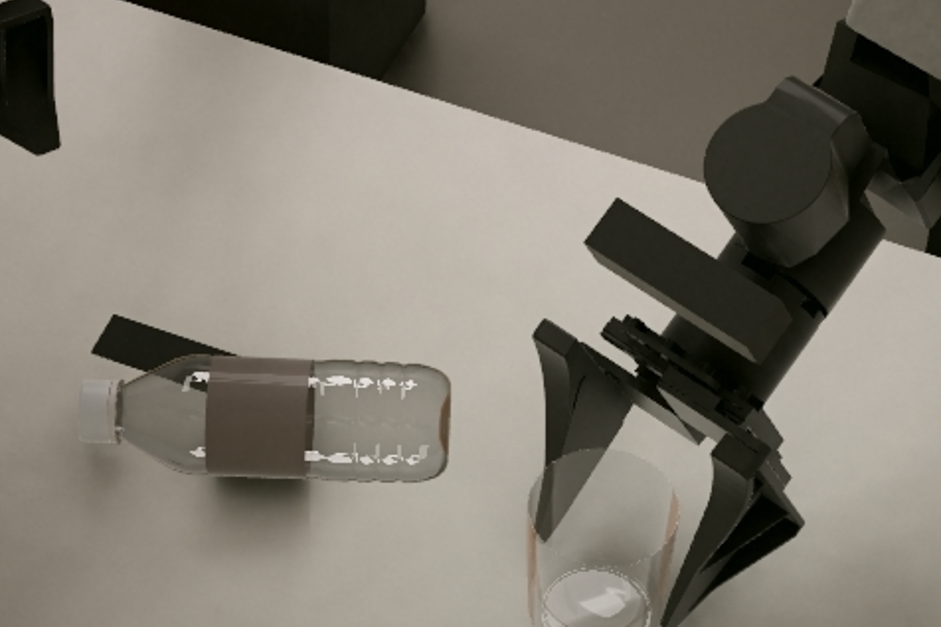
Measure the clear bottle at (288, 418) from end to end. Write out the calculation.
True size ≈ 16.2 cm
Endpoints: (109, 412), (450, 424)
Size in pixels = sqrt((450 - 109)^2 + (424 - 412)^2) = 341 px
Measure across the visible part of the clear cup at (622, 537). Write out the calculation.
True size ≈ 6.6 cm
Endpoints: (527, 537), (676, 537)
Size in pixels = 676 - 527 = 149 px
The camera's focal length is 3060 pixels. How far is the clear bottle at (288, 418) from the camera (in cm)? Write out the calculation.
Depth = focal length * true size / size in pixels = 3060 * 16.2 / 341 = 145.4 cm
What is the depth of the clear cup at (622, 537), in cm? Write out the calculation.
Depth = focal length * true size / size in pixels = 3060 * 6.6 / 149 = 135.5 cm
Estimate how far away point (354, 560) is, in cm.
144.3
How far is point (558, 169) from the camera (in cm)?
163.3
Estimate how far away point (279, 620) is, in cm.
141.6
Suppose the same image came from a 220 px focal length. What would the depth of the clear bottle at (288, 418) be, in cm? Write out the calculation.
Depth = focal length * true size / size in pixels = 220 * 16.2 / 341 = 10.5 cm
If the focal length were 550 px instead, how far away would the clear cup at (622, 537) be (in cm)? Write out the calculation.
Depth = focal length * true size / size in pixels = 550 * 6.6 / 149 = 24.4 cm
